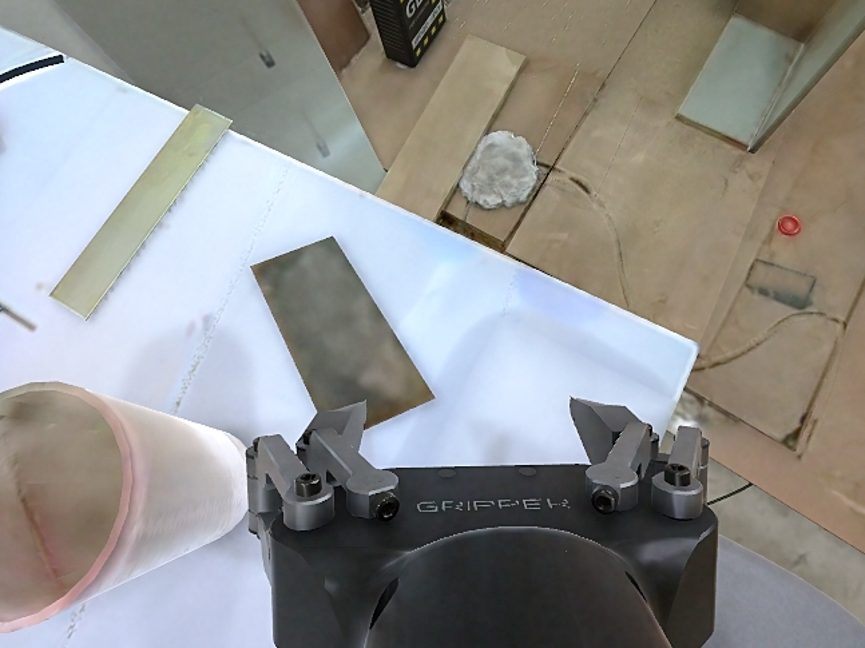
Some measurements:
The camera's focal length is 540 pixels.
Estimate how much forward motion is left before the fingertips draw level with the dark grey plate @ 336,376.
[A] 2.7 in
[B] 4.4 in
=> [A]
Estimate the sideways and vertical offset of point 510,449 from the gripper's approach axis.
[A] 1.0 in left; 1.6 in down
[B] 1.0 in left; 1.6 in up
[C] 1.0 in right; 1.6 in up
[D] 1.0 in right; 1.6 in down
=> [D]
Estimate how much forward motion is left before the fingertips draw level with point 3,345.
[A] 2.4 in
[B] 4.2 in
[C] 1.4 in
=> [B]
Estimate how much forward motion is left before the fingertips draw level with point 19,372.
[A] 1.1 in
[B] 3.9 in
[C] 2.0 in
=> [B]
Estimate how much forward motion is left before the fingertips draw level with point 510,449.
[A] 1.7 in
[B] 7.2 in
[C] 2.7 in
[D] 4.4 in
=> [A]
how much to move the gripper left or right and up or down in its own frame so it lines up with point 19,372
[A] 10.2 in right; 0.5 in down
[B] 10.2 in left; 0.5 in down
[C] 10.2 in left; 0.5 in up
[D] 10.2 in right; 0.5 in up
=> [B]
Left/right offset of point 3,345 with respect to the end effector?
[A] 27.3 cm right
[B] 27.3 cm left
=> [B]
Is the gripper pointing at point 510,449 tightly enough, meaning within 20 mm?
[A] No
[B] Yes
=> [A]
